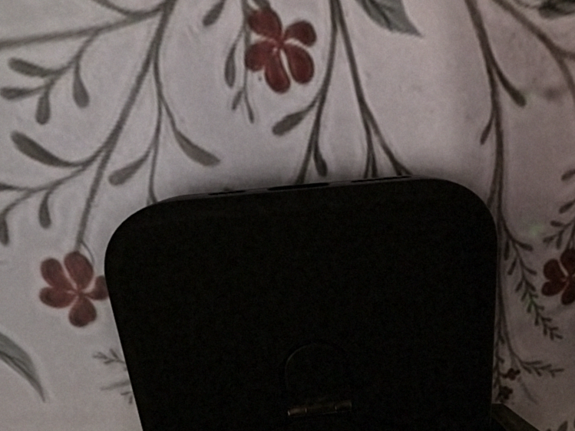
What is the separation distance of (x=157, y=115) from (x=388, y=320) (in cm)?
6.4

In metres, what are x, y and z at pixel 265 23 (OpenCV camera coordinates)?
(-0.004, -0.038, 0.077)

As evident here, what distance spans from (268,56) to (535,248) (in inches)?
3.05

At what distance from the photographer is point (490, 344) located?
0.230ft

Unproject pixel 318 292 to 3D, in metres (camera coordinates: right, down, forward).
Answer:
(0.006, 0.015, 0.069)

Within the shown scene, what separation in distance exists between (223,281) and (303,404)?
0.102 ft

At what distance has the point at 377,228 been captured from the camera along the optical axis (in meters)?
0.066

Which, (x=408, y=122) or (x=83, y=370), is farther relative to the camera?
(x=83, y=370)

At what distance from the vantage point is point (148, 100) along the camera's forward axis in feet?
0.269

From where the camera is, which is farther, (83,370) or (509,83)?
(83,370)

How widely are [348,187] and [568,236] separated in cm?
6.2

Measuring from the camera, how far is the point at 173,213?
0.067 meters

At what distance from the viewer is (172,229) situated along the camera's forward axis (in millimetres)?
68

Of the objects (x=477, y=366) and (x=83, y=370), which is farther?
(x=83, y=370)

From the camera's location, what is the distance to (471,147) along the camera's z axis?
80 millimetres

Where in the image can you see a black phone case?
[363,314]

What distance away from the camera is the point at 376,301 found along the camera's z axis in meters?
0.069

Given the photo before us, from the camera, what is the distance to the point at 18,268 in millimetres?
94
